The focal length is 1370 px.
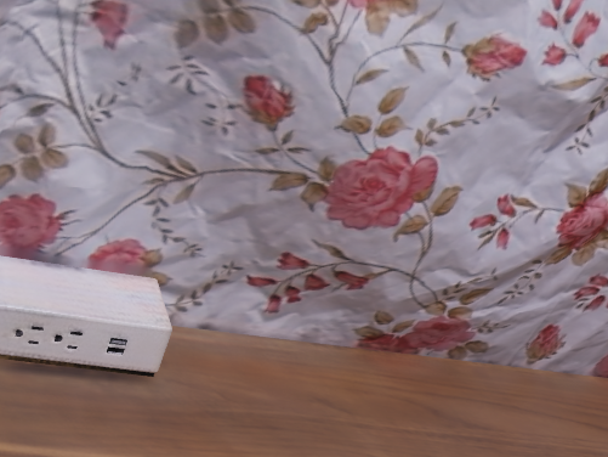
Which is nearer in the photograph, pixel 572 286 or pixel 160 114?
pixel 160 114

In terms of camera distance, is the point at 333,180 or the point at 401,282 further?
the point at 401,282

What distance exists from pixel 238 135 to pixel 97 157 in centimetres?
10.7

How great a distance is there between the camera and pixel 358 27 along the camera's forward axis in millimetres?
964

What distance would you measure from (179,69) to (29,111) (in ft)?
0.36

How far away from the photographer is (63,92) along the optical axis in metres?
0.98

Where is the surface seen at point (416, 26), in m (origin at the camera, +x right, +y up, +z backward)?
(0.080, 0.144, -0.984)

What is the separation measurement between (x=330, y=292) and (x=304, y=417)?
0.379 ft

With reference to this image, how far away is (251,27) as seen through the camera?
3.100ft

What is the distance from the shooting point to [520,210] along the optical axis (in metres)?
1.12

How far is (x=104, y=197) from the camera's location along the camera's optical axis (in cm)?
104.1

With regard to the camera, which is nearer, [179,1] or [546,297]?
[179,1]

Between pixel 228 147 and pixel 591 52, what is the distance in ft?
0.92

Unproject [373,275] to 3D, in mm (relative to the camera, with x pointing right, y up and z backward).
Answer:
(56, -38, -1124)

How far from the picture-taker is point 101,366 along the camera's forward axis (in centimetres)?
104.1

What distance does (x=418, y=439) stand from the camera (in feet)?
3.65

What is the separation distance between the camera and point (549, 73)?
103.9 cm
